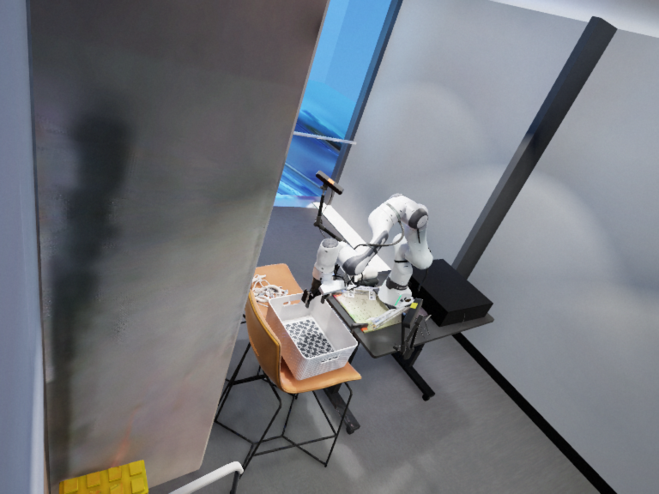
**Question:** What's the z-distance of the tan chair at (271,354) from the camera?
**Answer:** 1.61 m

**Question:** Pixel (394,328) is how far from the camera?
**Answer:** 2.21 m

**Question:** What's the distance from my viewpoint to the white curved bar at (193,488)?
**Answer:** 1.34 m

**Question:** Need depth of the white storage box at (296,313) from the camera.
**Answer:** 2.08 m

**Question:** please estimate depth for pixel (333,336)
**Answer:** 1.99 m

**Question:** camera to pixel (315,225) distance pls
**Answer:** 2.34 m

